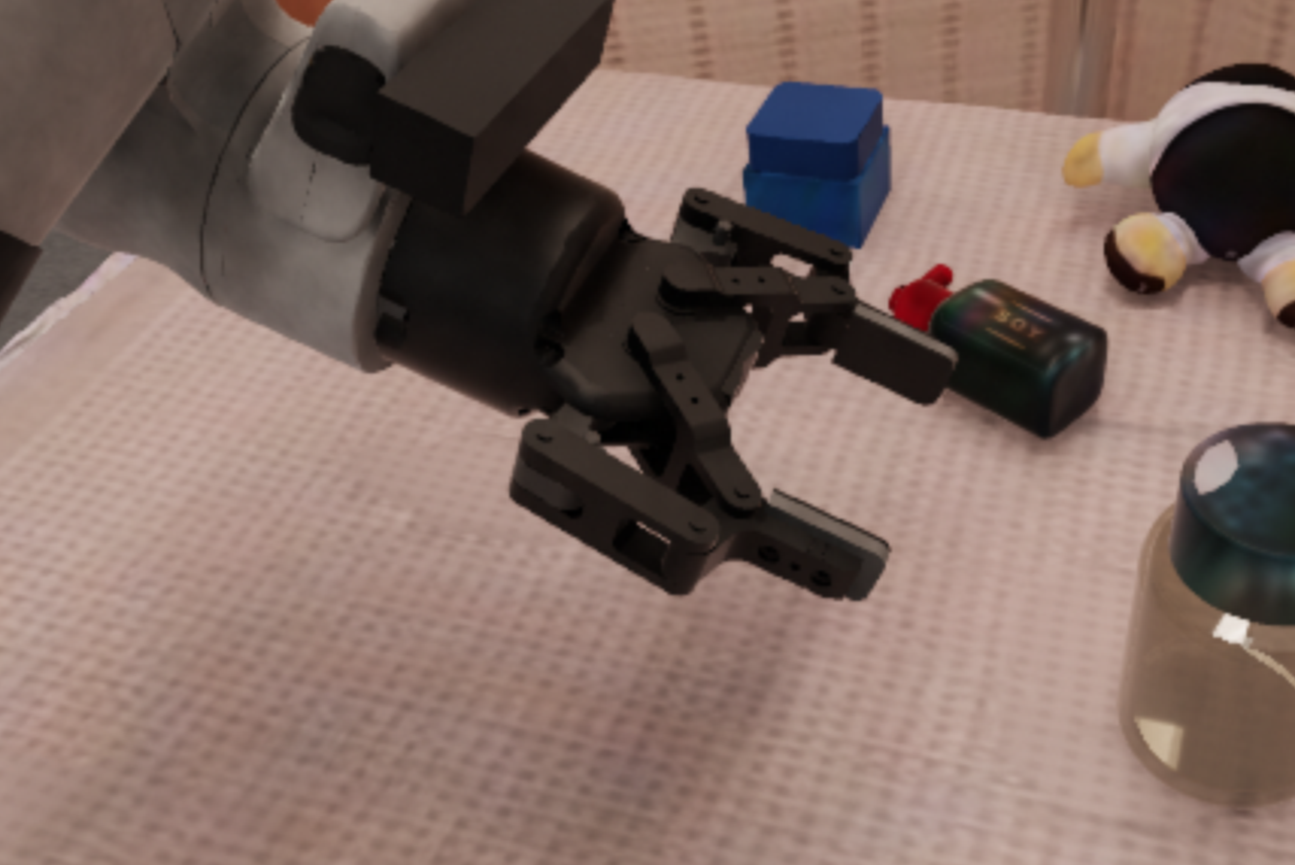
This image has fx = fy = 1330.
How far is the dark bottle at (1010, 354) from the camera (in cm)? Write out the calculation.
Real size ≈ 8.1 cm
Edge pixels: (931, 319), (1100, 395)
Size in pixels = √((1100 - 931)² + (395 - 319)²) = 185 px
Depth = focal length · real size / size in pixels = 1330 · 8.1 / 185 = 58.2 cm
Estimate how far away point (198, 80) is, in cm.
35.2
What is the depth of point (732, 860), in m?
0.439
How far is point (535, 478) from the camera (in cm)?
35.8
